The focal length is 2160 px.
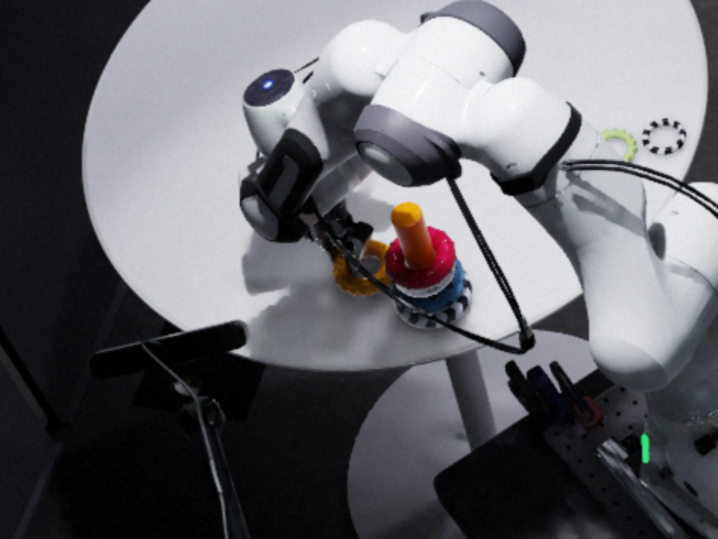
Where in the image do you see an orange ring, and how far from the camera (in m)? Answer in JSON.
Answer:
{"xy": [340, 271], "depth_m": 2.884}

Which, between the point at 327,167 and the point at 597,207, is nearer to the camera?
the point at 597,207

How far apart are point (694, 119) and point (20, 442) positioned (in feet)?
5.329

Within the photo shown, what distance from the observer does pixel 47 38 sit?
396.7cm

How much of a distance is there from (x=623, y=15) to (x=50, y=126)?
1.335 m

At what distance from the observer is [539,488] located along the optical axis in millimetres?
2647

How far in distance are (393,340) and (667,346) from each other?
2.156ft

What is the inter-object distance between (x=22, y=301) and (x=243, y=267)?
112.5 centimetres

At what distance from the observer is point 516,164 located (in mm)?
2194

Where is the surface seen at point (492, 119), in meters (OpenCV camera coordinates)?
(0.135, -0.152, 2.185)

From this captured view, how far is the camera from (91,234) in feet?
13.829

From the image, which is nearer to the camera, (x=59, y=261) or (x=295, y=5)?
(x=295, y=5)

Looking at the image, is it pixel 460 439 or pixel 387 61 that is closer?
pixel 387 61

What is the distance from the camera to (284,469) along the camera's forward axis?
402.3 cm

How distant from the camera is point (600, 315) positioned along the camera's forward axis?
7.406 feet

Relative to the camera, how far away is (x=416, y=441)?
398.0 centimetres

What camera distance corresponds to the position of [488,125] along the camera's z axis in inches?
86.13

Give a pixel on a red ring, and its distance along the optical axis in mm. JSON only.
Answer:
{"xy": [393, 254], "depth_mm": 2780}

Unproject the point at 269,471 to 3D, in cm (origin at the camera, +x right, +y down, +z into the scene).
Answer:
(-16.7, 37.6, 402.8)
